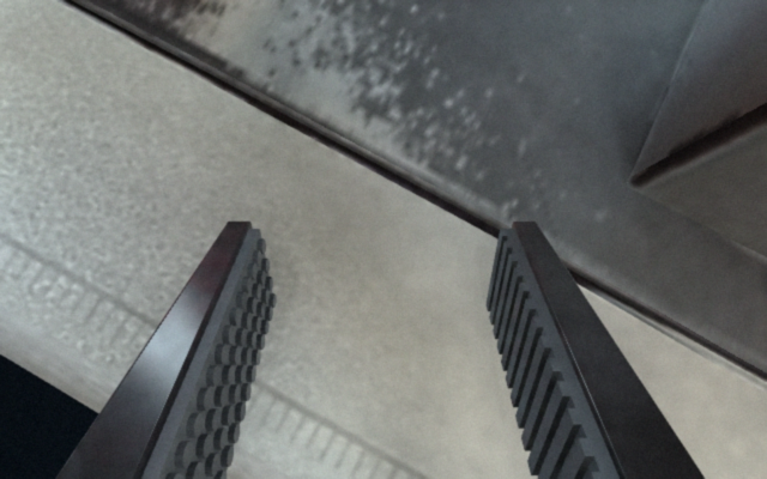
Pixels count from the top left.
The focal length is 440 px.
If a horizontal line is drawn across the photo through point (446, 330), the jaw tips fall above it.
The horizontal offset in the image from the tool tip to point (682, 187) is 9 cm right.
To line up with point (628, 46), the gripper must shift right.
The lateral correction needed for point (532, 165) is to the right.
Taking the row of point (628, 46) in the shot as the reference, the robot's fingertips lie below it.
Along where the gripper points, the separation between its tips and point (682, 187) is 4 cm.
